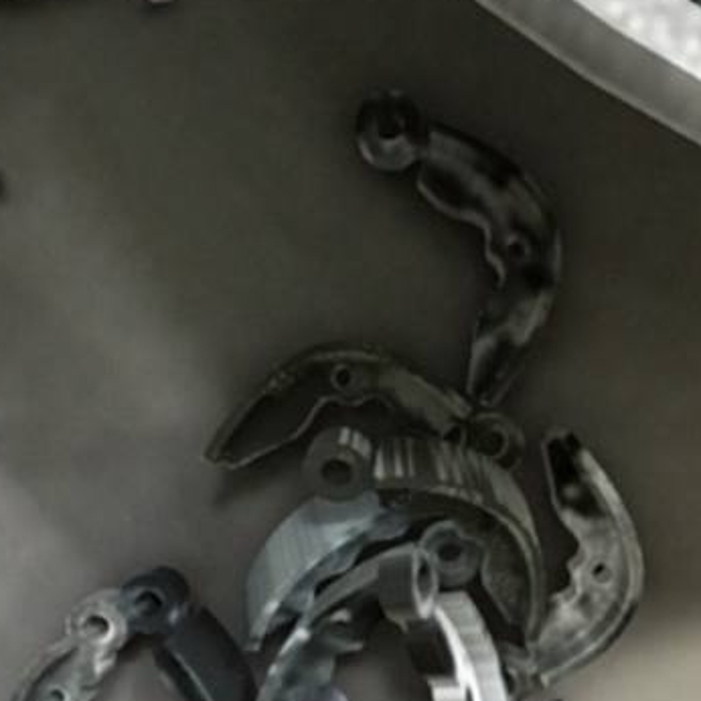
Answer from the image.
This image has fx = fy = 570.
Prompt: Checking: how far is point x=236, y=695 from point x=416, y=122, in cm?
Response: It comes to 16.2 centimetres.

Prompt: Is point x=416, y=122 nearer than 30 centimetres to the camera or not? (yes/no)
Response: yes

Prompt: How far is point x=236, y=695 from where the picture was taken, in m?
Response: 0.153 metres from the camera.

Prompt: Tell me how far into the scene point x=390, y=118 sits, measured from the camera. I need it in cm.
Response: About 16.2 centimetres from the camera.

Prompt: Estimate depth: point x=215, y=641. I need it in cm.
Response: Approximately 16.1 centimetres.

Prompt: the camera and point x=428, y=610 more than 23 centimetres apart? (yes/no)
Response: no

